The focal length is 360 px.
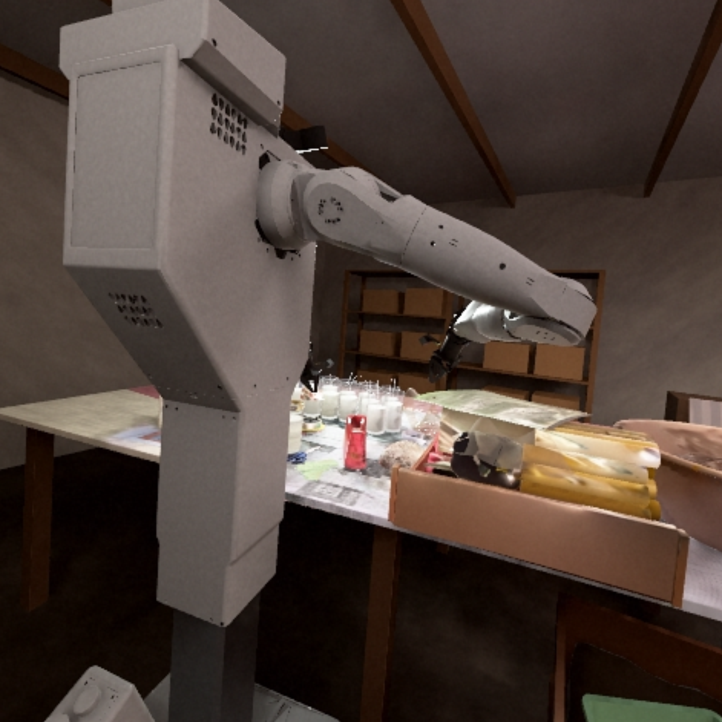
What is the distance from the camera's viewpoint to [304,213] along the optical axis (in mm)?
611

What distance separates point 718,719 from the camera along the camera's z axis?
62.9cm

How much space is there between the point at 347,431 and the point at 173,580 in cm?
54.8

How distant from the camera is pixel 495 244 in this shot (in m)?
0.54

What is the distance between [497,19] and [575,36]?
0.41 metres

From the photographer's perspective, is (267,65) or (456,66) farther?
(456,66)

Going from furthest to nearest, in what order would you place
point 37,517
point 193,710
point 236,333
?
point 37,517
point 193,710
point 236,333

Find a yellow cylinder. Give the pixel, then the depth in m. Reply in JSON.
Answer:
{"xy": [623, 488], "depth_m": 0.642}

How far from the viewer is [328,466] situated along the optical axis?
1057mm

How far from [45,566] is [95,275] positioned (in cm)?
164.4

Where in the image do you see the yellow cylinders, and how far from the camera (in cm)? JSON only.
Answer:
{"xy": [595, 445], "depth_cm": 68.5}

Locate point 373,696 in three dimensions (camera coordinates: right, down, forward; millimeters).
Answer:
(40, 832, 970)

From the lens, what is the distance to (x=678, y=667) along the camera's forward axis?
807 millimetres

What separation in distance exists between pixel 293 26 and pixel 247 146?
1.83m

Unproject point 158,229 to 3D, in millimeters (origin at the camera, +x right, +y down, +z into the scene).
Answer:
(-247, -168, 451)

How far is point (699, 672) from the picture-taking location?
787 mm

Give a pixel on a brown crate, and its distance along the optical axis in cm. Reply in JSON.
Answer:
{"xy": [592, 537], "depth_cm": 63.0}

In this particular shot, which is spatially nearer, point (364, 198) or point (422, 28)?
point (364, 198)

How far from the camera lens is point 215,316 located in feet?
1.79

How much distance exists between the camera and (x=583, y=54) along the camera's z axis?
5.464 ft
